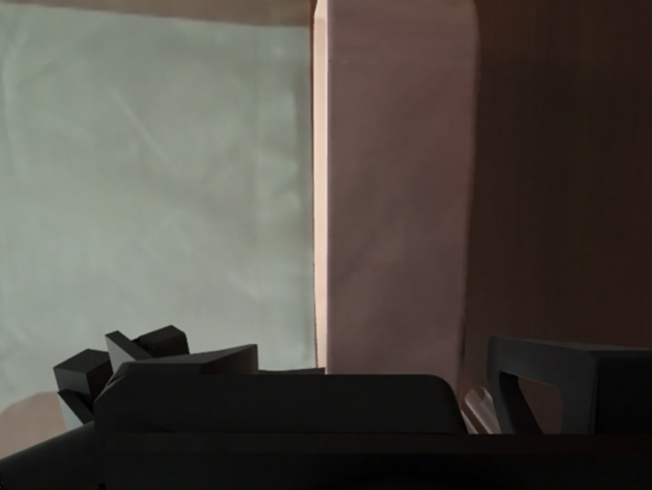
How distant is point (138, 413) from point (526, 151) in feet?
0.701

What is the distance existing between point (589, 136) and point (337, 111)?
115mm

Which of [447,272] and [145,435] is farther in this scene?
[447,272]

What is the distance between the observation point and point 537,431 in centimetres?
18.8

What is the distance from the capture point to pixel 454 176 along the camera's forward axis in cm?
19.0

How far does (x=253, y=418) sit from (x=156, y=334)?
17.2 centimetres

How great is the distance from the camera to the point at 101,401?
12.8 centimetres

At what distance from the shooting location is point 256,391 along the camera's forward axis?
0.132 meters

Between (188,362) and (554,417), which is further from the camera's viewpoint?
(554,417)

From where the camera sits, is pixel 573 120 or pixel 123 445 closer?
pixel 123 445

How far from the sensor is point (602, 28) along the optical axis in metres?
0.236

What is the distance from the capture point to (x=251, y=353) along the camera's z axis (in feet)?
0.649

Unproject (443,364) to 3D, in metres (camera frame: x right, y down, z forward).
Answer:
(0.036, 0.037, 0.206)

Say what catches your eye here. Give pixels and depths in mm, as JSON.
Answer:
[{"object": "long tray", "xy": [400, 144], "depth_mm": 185}]

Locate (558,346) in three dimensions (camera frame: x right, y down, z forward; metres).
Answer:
(0.054, 0.023, 0.156)

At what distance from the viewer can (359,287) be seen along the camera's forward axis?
7.68 inches

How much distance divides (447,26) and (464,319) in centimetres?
8.7

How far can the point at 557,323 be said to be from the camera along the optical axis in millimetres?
276
